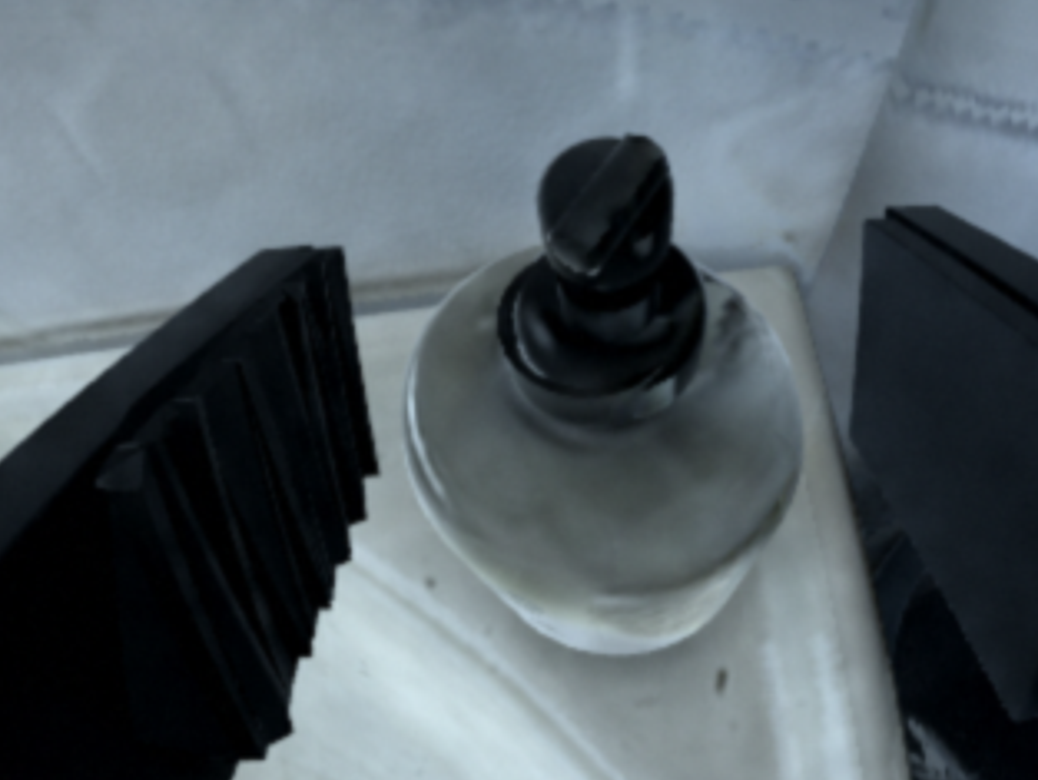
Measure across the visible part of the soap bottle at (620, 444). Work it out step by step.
Physical size ≈ 7.0 cm
Edges: (453, 289), (752, 567)
Size in pixels = √((752 − 453)² + (567 − 289)²) = 408 px
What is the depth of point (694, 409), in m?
0.114
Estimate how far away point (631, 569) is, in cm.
11.4
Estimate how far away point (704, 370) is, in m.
0.117
